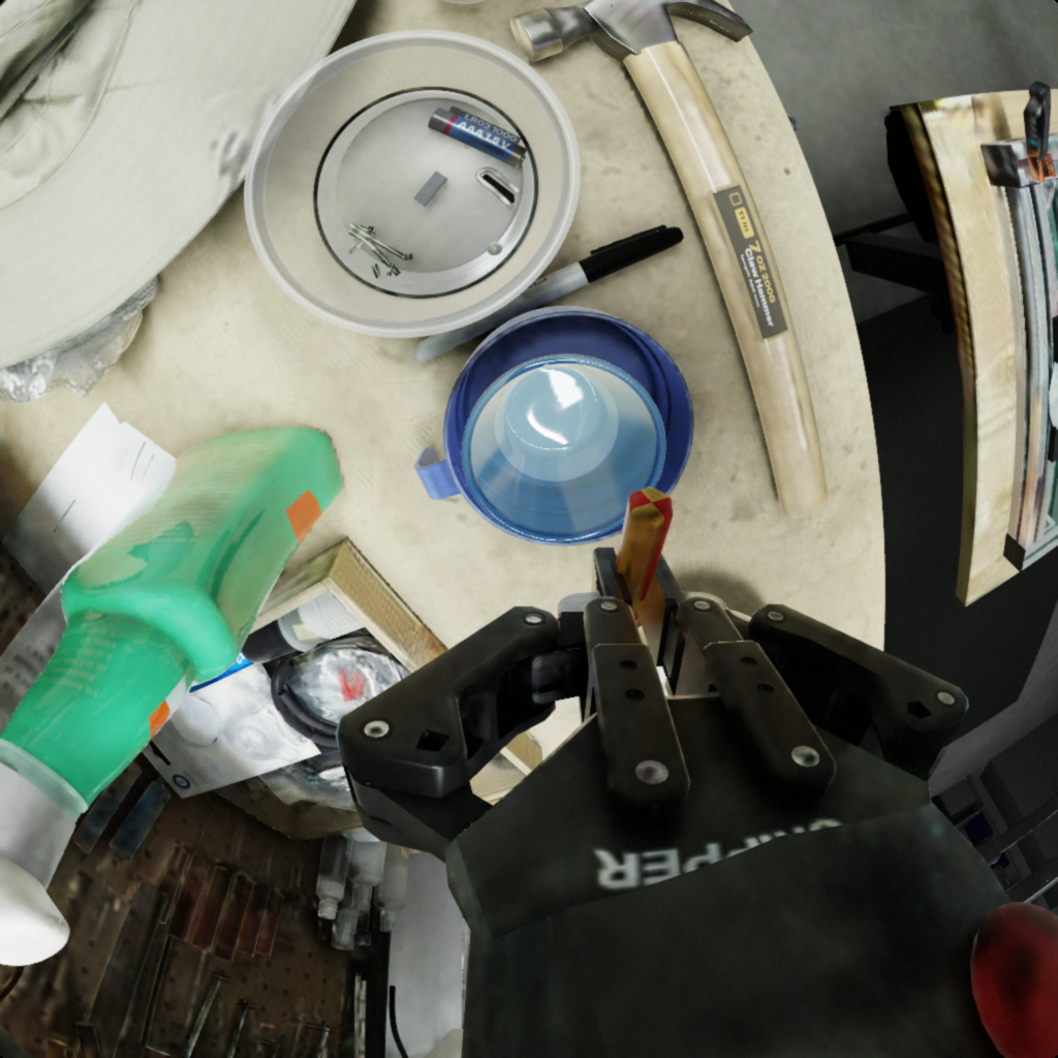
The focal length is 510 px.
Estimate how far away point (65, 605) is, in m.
0.14
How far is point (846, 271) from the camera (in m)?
1.01
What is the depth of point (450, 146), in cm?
17.8
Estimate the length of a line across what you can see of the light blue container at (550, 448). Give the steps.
Actual size: about 8.0 cm
Edges: (462, 448), (665, 448)
Size in the image = 665 - 462 = 203 px
